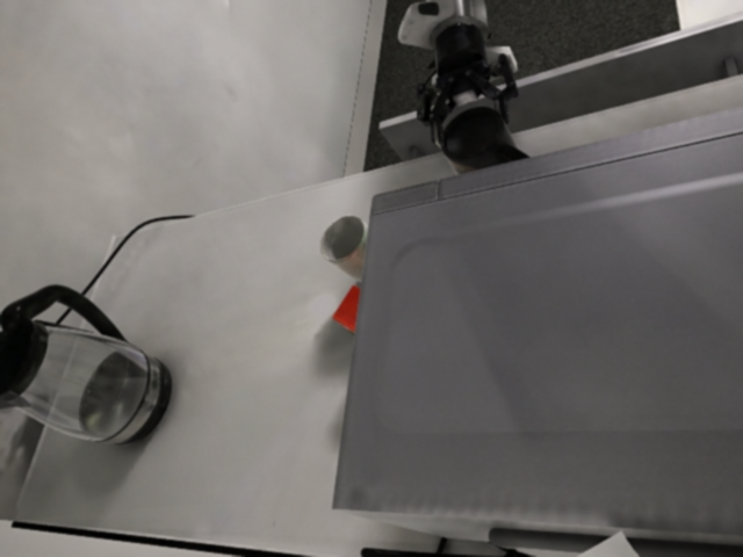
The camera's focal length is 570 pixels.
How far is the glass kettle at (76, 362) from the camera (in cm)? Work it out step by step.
True size ≈ 19.4 cm
Edges: (52, 427), (97, 307)
Apparent size = sqrt((97 - 52)^2 + (427 - 307)^2) = 128 px
Distance from the camera = focal length * true size / apparent size = 570 * 19.4 / 128 = 86.4 cm
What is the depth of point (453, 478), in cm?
38.6
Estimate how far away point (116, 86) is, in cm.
130.8
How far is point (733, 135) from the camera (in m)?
0.398
